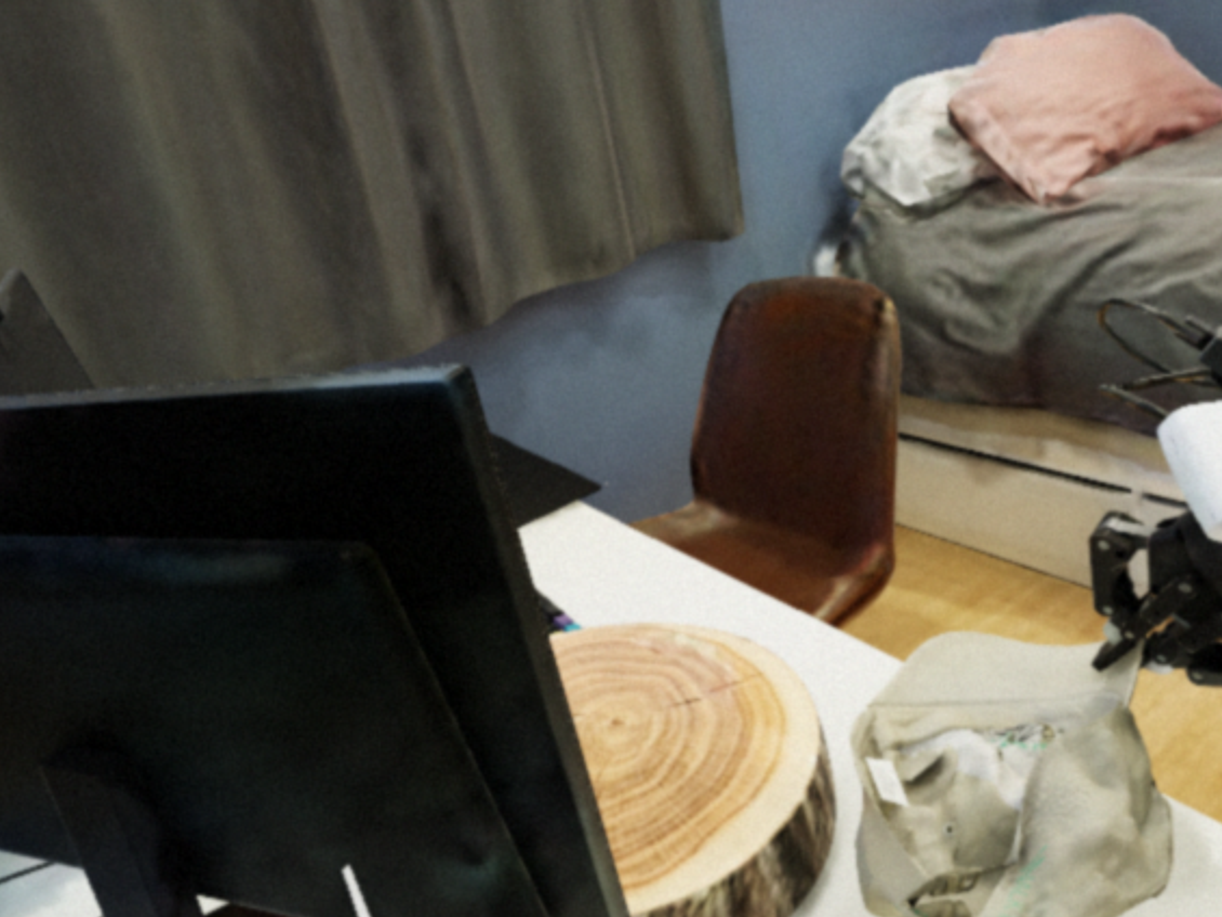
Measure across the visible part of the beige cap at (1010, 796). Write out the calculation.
Real span ≈ 15.6 cm
Edges: (863, 802), (1159, 790)
Span in pixels = √((1159 - 863)² + (802 - 790)²) = 296 px
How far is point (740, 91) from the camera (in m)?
2.13
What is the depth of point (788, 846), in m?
0.62
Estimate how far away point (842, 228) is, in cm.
242.5
